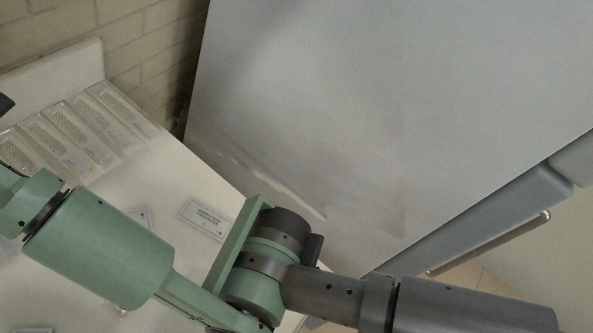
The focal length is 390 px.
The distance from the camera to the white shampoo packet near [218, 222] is 0.692 meters.
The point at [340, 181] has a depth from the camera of 0.868 meters.
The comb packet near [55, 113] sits 0.696 meters from the camera.
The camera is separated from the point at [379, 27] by 0.609 meters.
